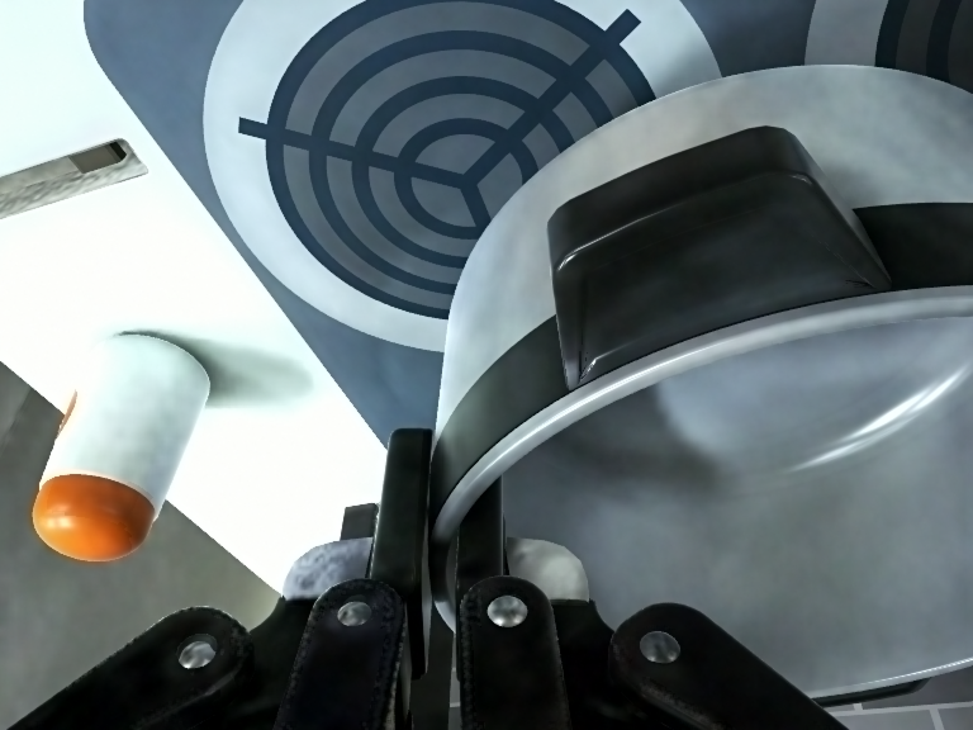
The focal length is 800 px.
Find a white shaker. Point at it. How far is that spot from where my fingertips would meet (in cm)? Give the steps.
Where the fingertips would meet: pixel (448, 470), depth ≈ 14.5 cm
White shaker: pixel (123, 440), depth ≈ 20.3 cm
Forward = object depth − fingertip depth = 20.3 − 14.5 = 5.8 cm
Right of the fingertips ≈ -8.6 cm
Down from the fingertips ≈ 0.0 cm
Distance = √(forward² + right² + down²) = √(5.8² + (-8.6)² + 0.0²) = 10.4 cm
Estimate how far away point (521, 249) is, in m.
0.123
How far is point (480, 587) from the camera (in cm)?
10.2
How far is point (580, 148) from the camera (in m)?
0.126
